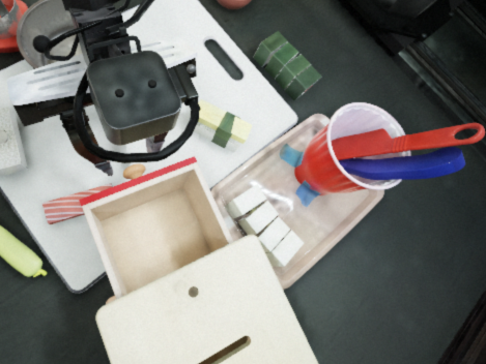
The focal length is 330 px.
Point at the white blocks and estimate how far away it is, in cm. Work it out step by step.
Position in the image: (233, 208)
Edges: (229, 212), (262, 191)
Size in pixels = sqrt((262 - 229)^2 + (212 - 191)^2) = 39 px
Real size: about 4.9 cm
Depth = focal length * real size / size in pixels = 330 * 4.9 / 39 = 41.5 cm
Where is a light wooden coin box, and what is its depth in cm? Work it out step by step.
Position in the image: (187, 308)
Edges: (104, 345), (271, 266)
Size in pixels = sqrt((271 - 104)^2 + (345 - 266)^2) = 185 px
Real size: about 14.9 cm
Depth = focal length * real size / size in pixels = 330 * 14.9 / 185 = 26.6 cm
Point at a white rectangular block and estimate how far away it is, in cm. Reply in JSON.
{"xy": [5, 144], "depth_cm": 35.6}
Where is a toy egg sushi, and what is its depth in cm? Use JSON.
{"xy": [210, 119], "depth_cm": 40.2}
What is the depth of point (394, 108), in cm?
52.3
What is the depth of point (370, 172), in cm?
35.7
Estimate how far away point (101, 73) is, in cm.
19.0
